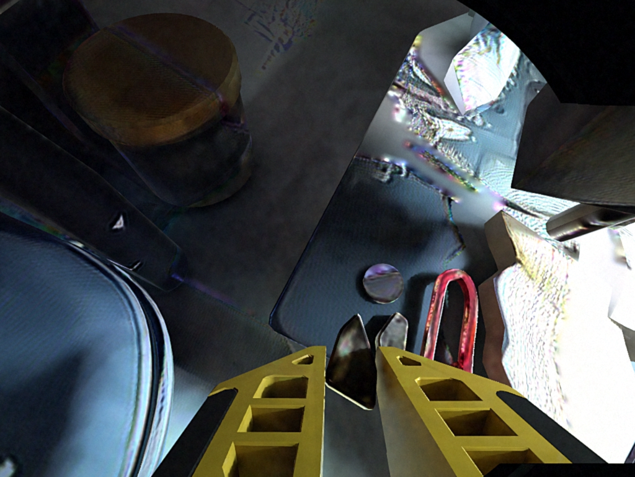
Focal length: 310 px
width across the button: 21 millimeters.
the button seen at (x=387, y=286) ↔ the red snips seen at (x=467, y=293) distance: 38 millimeters.
